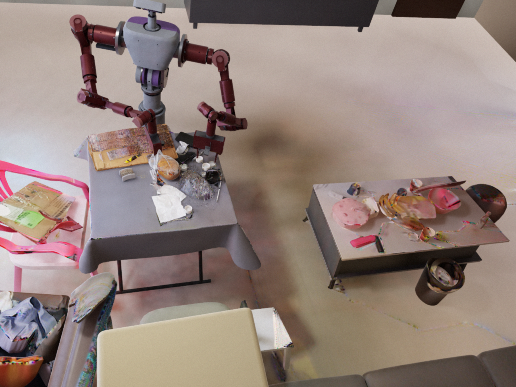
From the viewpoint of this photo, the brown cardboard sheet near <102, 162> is 2.55m away.
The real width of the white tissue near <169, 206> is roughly 0.13m.
